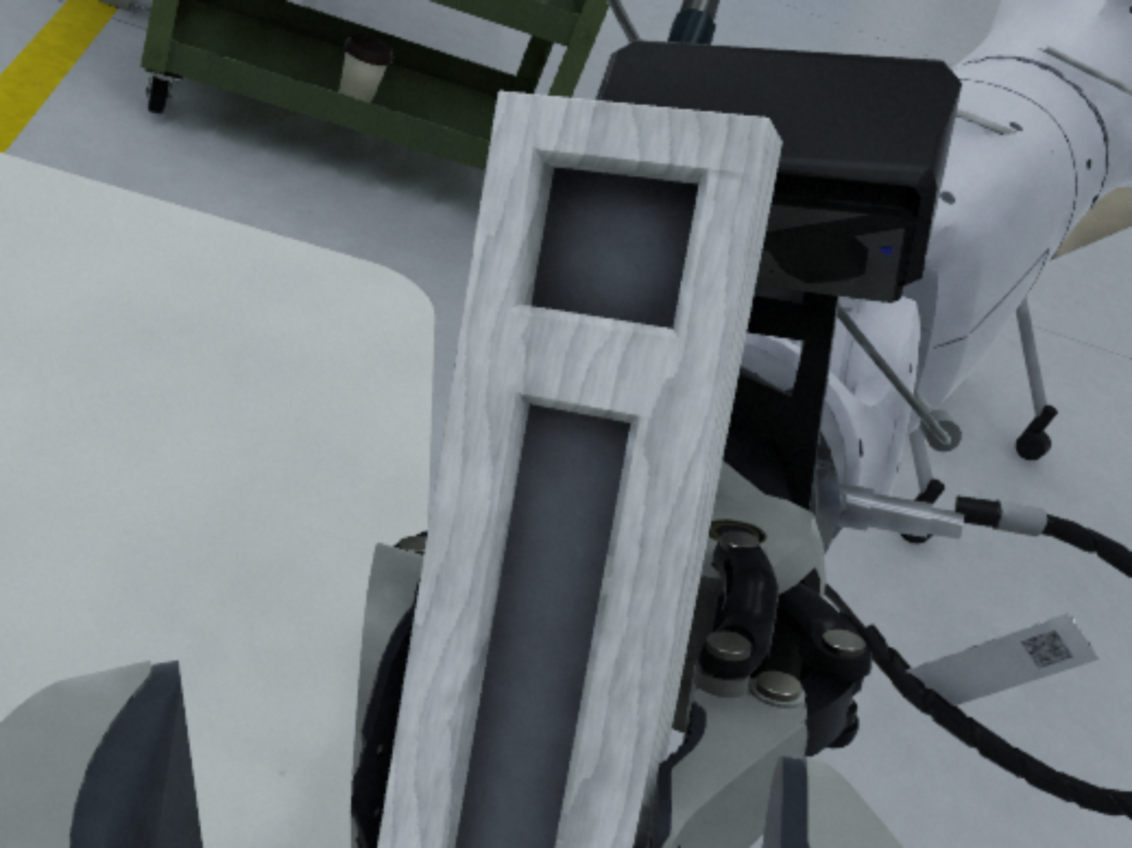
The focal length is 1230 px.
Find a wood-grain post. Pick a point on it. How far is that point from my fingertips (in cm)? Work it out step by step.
Where the fingertips would meet: pixel (483, 783), depth ≈ 12.6 cm
Wood-grain post: pixel (587, 598), depth ≈ 19.6 cm
Ahead = object depth - fingertip depth = 19.6 - 12.6 = 7.0 cm
Right of the fingertips ≈ 1.9 cm
Down from the fingertips ≈ -1.0 cm
Straight-line distance = √(ahead² + right² + down²) = √(7.0² + 1.9² + (-1.0)²) = 7.3 cm
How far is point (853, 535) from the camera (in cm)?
184.0
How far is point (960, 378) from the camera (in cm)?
45.4
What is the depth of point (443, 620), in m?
0.201
